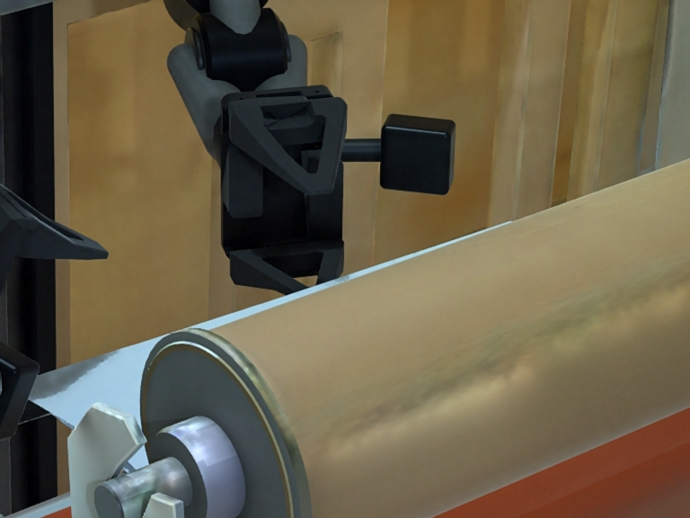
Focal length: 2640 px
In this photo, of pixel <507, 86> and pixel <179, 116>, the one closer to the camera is pixel <507, 86>.
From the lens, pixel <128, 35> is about 9 feet away.
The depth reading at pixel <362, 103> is 7 feet.
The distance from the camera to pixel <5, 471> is 6 feet.
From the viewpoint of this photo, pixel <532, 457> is 3 feet away.
